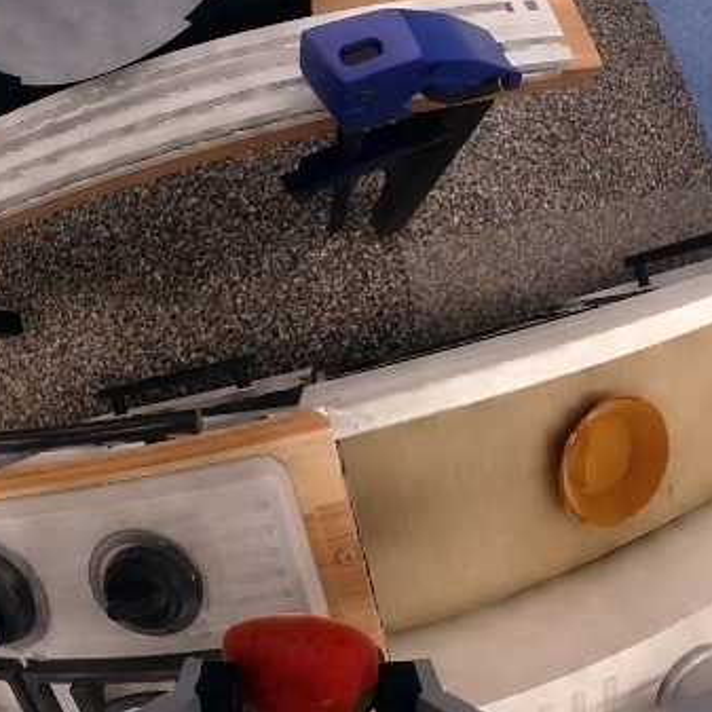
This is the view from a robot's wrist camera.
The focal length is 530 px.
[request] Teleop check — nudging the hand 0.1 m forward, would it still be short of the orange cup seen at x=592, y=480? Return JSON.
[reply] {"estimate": true}
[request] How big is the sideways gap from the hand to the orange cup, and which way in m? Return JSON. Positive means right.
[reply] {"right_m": 0.18}
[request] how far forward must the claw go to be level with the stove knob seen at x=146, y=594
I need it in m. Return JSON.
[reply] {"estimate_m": 0.04}
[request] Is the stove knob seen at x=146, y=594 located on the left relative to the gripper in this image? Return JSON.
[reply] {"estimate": true}
